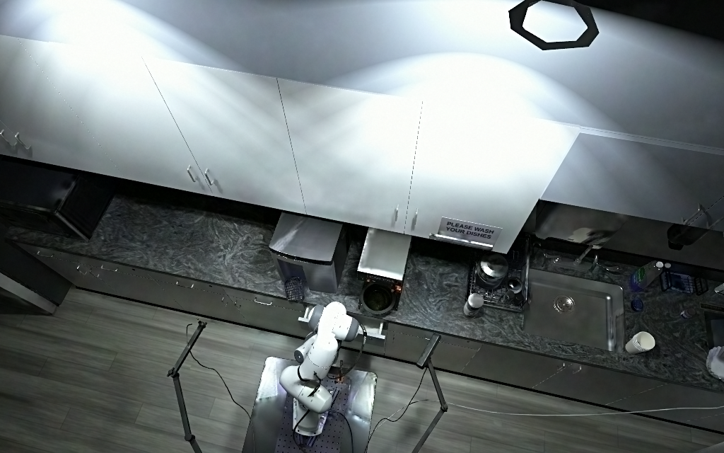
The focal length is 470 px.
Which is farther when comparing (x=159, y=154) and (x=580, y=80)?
(x=159, y=154)

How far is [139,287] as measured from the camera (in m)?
3.098

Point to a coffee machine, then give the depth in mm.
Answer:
(387, 260), 2193 mm

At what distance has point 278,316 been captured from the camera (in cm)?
295.5

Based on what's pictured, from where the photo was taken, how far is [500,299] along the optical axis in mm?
2414

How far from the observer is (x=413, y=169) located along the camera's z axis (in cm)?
179.4

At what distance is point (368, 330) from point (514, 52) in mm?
1797

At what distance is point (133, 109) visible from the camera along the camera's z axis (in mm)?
1873

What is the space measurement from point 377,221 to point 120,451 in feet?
7.432

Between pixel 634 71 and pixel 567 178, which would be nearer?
pixel 634 71

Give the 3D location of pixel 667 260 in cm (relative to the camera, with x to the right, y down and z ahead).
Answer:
(166.0, 18.2, 255.5)

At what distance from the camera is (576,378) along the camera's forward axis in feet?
8.795

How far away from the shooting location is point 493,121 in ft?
4.879

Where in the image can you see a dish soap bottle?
(647, 277)

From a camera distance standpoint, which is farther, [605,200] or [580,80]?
[605,200]

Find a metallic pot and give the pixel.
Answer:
[493,262]

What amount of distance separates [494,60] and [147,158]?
1.631 meters

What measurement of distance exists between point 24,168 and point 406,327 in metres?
2.266

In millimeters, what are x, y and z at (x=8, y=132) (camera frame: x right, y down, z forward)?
(-1709, -453, 2274)

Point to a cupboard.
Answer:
[215, 303]

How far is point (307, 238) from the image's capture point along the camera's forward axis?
2.287 meters
